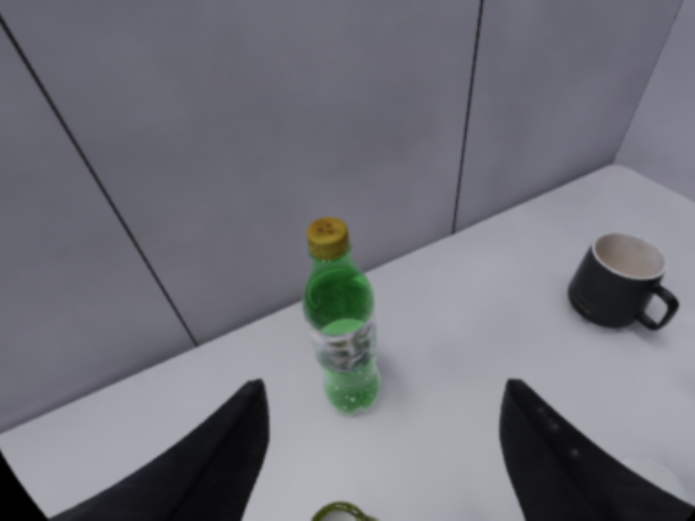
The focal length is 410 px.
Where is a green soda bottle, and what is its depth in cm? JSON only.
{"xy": [349, 388], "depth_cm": 40.3}
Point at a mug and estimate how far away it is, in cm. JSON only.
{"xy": [614, 303], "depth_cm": 48.5}
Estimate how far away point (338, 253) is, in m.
0.294
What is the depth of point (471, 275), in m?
0.593
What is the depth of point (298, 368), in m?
0.492
